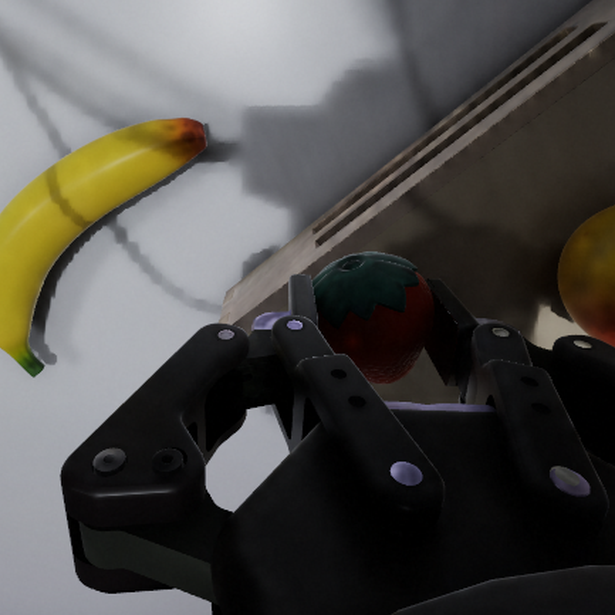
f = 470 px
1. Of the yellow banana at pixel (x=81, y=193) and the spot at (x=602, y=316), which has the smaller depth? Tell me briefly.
The spot at (x=602, y=316) sits closer.
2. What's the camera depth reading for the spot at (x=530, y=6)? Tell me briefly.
Looks like 21.9 centimetres.
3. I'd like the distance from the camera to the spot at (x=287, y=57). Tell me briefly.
The depth is 22.1 centimetres.
